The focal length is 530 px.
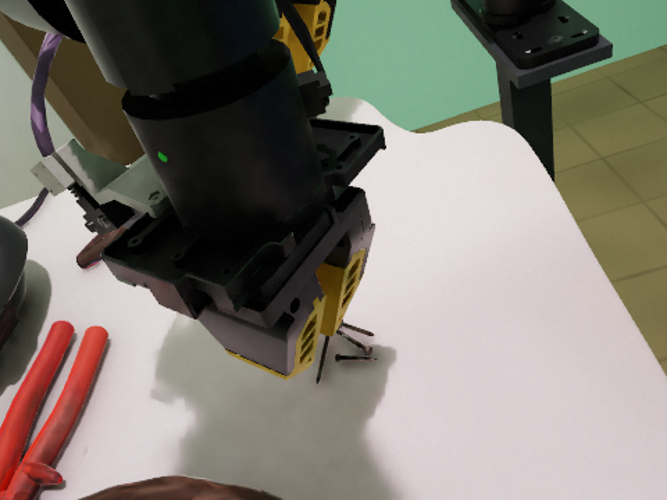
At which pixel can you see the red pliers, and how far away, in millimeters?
[13, 442], 348 millimeters

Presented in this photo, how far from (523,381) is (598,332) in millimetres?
50

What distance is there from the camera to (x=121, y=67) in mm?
144

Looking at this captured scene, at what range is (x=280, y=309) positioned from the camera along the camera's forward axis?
17.5cm

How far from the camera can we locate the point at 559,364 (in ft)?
0.93

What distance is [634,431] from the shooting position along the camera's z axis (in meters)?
0.25

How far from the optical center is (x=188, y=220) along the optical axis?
7.22 inches

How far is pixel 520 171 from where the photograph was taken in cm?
39.4

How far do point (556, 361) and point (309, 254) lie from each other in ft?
0.57

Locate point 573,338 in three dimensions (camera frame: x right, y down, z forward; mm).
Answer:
(131, 48, 290)

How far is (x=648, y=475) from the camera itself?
9.24 inches

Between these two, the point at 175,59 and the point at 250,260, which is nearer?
the point at 175,59

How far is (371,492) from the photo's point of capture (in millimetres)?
267

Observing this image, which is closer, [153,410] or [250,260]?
[250,260]

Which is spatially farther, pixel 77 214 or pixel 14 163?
pixel 14 163

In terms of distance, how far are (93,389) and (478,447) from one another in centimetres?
27.0

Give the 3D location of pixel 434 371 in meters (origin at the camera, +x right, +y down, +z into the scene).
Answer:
(0.057, 0.070, 0.303)

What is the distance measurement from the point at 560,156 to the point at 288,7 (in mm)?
1497
